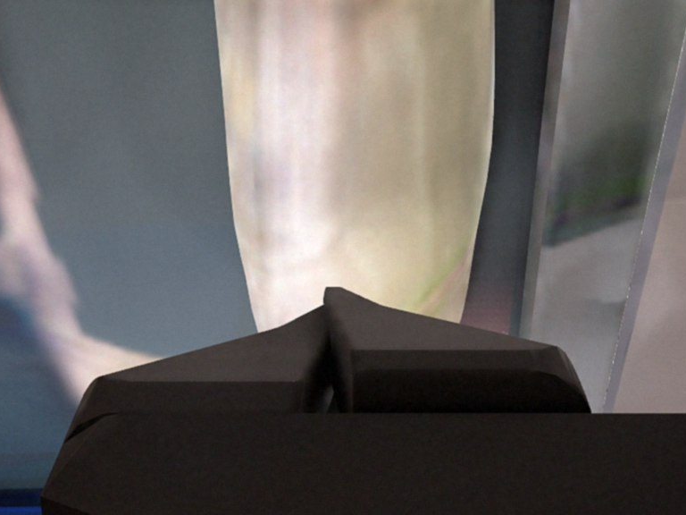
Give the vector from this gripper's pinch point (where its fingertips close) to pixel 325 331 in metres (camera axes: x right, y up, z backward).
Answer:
(0.000, 0.003, 0.040)

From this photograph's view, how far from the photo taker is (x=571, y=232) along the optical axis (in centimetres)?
27.3

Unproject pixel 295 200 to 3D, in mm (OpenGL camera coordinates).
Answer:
(-10, 12, -220)

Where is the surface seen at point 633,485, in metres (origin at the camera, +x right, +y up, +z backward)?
(0.022, -0.017, -0.077)

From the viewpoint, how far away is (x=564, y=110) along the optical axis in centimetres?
24.3

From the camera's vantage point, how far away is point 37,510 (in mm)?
404

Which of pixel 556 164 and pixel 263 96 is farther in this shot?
pixel 556 164

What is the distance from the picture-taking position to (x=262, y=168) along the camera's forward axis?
0.704 ft

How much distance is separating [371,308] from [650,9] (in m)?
0.133

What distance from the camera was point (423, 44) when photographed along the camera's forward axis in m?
0.199

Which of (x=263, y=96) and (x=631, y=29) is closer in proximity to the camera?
(x=263, y=96)

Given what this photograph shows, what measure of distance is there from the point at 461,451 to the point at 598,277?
0.708 ft

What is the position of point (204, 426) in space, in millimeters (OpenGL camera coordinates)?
(-11, -14, -81)

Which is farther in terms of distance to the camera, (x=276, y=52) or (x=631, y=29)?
(x=631, y=29)

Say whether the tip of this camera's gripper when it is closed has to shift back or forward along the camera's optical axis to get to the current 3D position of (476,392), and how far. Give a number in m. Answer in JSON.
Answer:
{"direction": "back", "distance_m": 0.080}

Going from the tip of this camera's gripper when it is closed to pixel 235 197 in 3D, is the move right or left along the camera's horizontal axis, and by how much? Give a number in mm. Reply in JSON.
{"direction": "left", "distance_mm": 23}

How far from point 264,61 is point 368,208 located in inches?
1.90

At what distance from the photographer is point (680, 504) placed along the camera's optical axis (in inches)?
2.94

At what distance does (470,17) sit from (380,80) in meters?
0.023

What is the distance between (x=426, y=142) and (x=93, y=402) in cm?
14.6

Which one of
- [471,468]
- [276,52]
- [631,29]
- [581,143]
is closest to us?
[471,468]

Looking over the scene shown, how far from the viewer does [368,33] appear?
7.49 inches

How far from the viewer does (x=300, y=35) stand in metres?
0.187

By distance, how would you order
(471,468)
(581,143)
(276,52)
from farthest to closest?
1. (581,143)
2. (276,52)
3. (471,468)

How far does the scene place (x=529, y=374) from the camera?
0.273 feet

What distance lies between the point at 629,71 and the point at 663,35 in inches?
0.45

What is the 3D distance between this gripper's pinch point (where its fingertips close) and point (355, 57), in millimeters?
59
